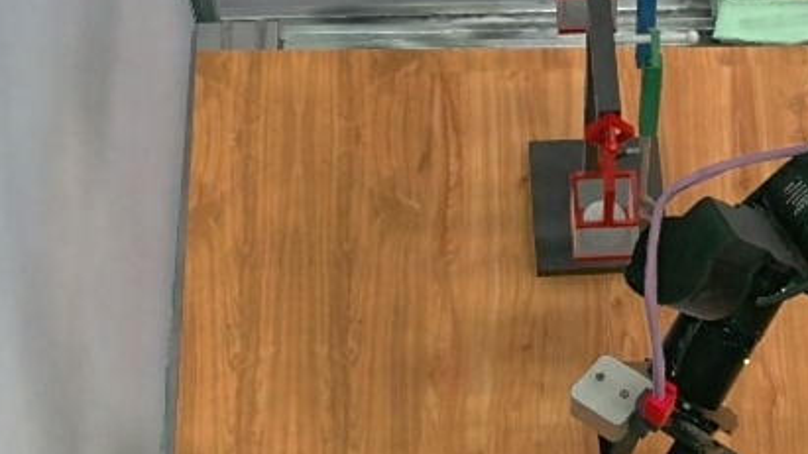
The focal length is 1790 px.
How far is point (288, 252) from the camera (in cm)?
146.1
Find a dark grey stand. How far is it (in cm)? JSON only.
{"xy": [596, 63], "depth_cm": 123.1}
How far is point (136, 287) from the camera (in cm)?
131.8
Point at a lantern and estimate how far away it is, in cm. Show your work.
Location: (620, 223)
Opposite edges: (572, 186), (636, 186)
Size in the image = 636 - 572 = 64 px
Physical size ~ 4.6 cm
Distance = focal length * physical size / size in the image = 1790 * 4.6 / 64 = 128.7 cm
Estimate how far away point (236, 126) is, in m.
1.516
